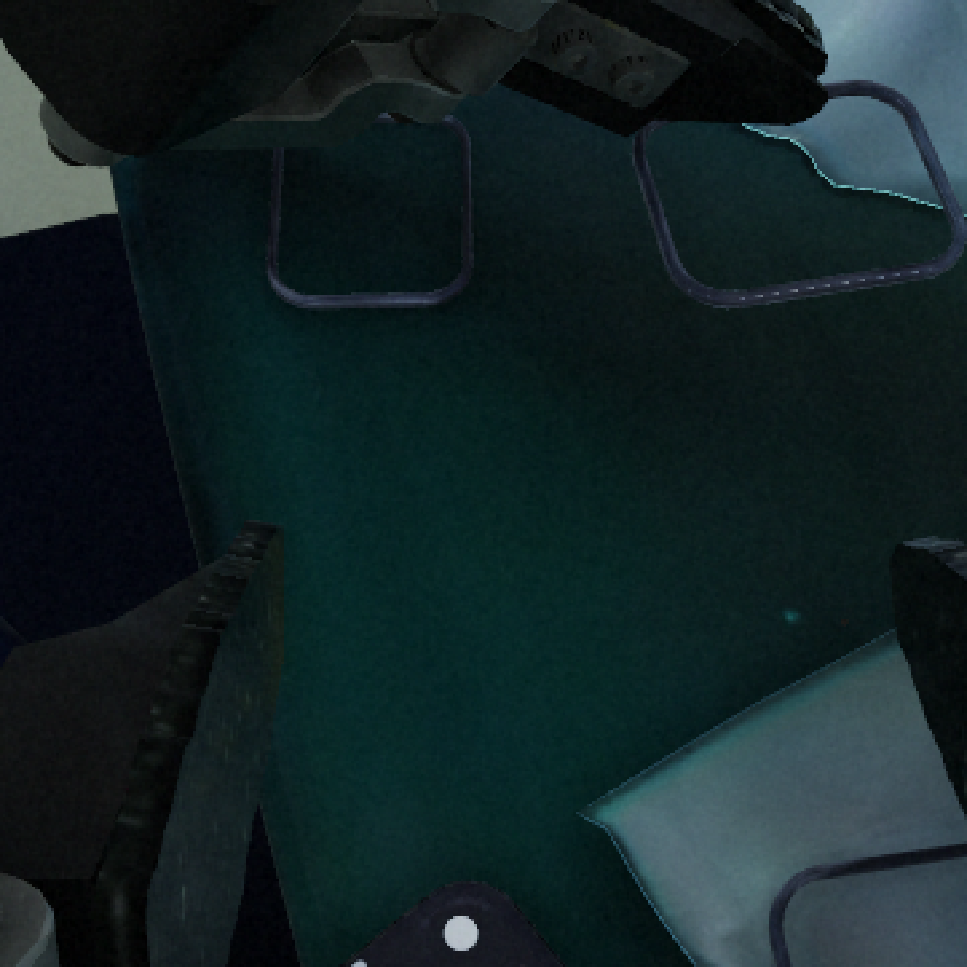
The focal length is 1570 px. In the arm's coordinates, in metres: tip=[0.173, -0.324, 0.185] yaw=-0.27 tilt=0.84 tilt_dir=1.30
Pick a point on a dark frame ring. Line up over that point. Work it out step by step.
Dark frame ring: at (802, 290)
Spot straight below the gripper: (542, 868)
Offset right in the picture ≈ 0.037 m
Offset up in the picture ≈ 0.067 m
Picture right, in the arm's axes = (cos(yaw), sin(yaw)) = (cos(-0.27), sin(-0.27)) = (0.964, -0.267)
Picture up, in the arm's axes = (-sin(yaw), cos(yaw)) = (0.267, 0.964)
Move = offset right × picture right + offset up × picture up = 0.037 × (0.964, -0.267) + 0.067 × (0.267, 0.964) = (0.054, 0.055) m
Goal = tip + move = (0.173, -0.324) + (0.054, 0.055) = (0.227, -0.269) m
Length of the move = √(0.054² + 0.055²) = 0.077 m
Already lined up (within 0.02 m)? 0.077 ≥ 0.02, so no
